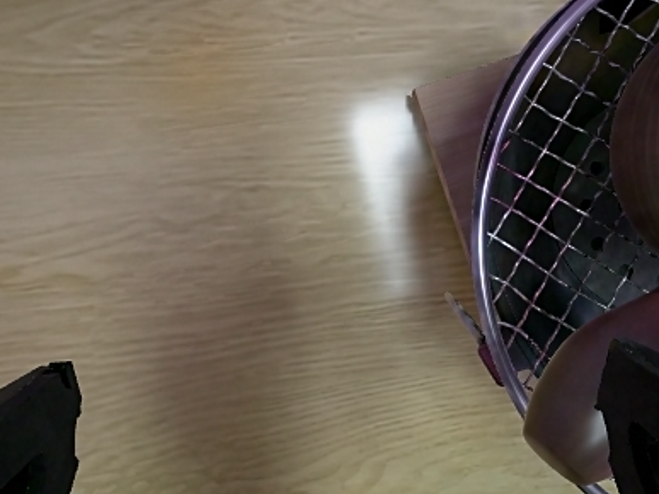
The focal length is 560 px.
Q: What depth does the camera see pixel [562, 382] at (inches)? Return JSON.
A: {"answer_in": 5.8}
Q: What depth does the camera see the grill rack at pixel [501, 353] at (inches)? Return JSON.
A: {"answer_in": 8.5}
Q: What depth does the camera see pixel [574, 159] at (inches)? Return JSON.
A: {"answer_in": 11.7}
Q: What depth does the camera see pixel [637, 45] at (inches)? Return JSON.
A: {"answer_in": 10.8}
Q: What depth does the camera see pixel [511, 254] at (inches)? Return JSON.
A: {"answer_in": 10.8}
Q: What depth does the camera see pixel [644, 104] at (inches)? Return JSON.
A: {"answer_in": 6.8}
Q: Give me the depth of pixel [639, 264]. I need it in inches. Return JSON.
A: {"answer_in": 11.9}
